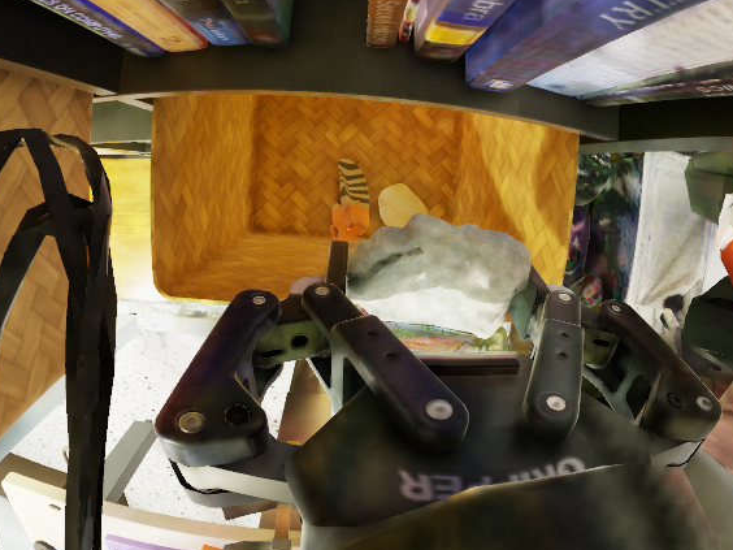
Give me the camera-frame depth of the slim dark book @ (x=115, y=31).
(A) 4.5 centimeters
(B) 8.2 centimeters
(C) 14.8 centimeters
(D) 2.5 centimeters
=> (C) 14.8 centimeters
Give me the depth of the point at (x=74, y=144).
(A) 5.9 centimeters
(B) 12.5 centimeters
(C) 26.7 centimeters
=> (A) 5.9 centimeters
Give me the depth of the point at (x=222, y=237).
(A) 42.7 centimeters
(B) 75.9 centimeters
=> (A) 42.7 centimeters
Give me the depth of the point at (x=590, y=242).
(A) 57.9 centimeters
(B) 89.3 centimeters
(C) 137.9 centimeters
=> (C) 137.9 centimeters
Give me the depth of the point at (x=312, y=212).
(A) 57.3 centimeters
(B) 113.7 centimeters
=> (A) 57.3 centimeters
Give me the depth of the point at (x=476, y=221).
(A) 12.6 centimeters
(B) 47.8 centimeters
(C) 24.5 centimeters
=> (B) 47.8 centimeters
